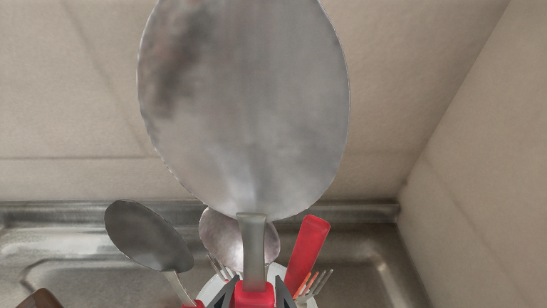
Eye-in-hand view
Which has more distance from the camera: pixel (393, 92) or the red handled fork at (228, 280)? Answer in JSON.
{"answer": "pixel (393, 92)"}
How far does the camera sit from pixel (508, 303) (millimeters)? Answer in JSON.
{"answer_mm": 164}
For my depth test, please say which of the red handled spoon at (141, 229) and the flat handled fork at (299, 298) is the farther object. Answer in JSON.
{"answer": "flat handled fork"}
is pixel (82, 209) nearer to camera compared to pixel (402, 11)
Answer in JSON.
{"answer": false}
Depth estimate for pixel (325, 233), please. (Unit: millimeters) Answer in JSON.
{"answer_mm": 132}
I want to know how far pixel (273, 136) is from the camera. (Unit: millimeters) Answer in JSON.
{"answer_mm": 55}
Tell me the distance from the viewpoint to pixel (13, 276). (Unit: millimeters) Answer in JSON.
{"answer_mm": 283}
